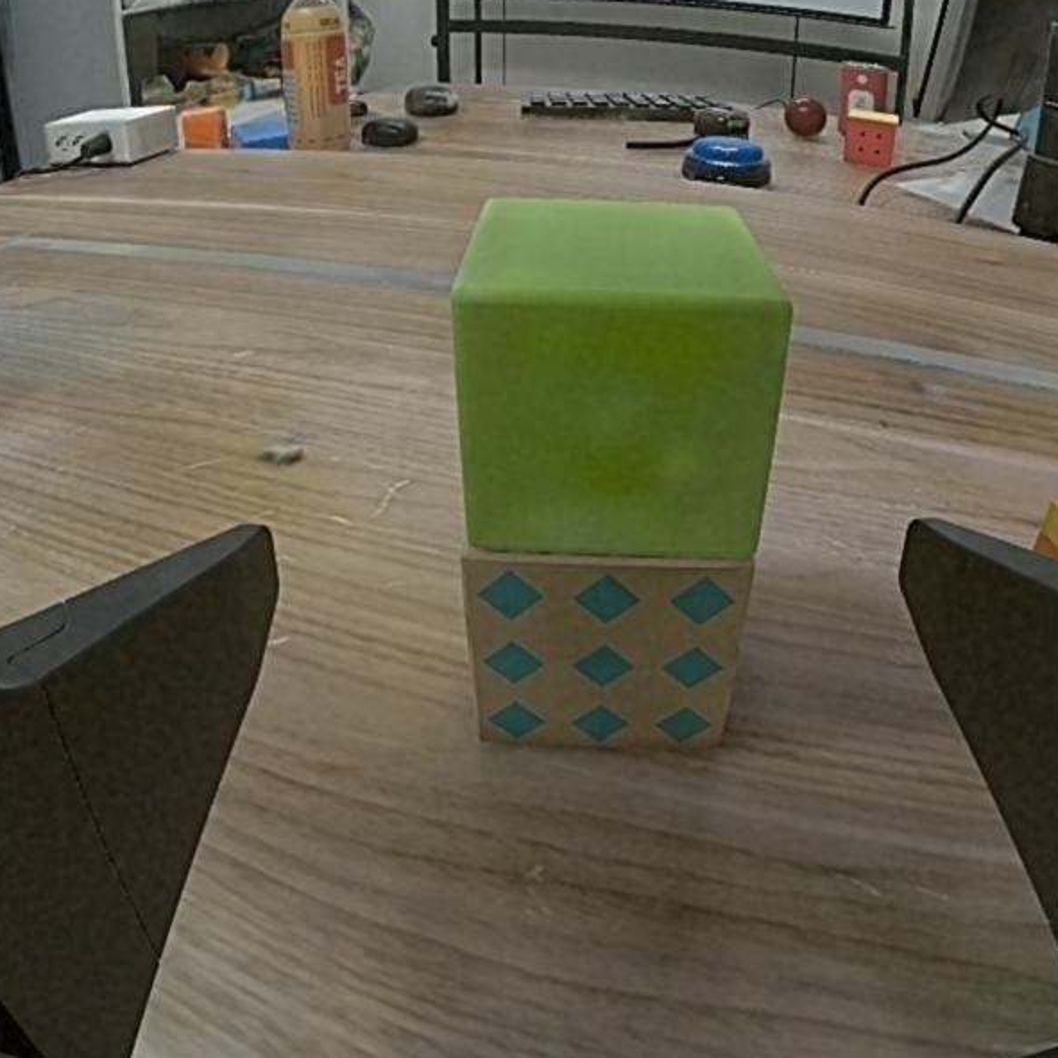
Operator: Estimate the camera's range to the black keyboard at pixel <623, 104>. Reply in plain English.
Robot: Looking through the camera, the black keyboard at pixel <623, 104> is about 103.4 cm away.
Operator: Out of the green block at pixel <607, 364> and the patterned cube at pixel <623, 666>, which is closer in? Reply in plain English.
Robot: Checking the green block at pixel <607, 364> against the patterned cube at pixel <623, 666>, the one with less depth is the green block.
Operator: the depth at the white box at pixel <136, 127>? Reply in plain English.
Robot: The depth of the white box at pixel <136, 127> is 69.0 cm.
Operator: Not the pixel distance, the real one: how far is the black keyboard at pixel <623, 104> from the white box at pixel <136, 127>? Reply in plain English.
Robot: The vector from the black keyboard at pixel <623, 104> to the white box at pixel <136, 127> has a length of 60.8 cm.
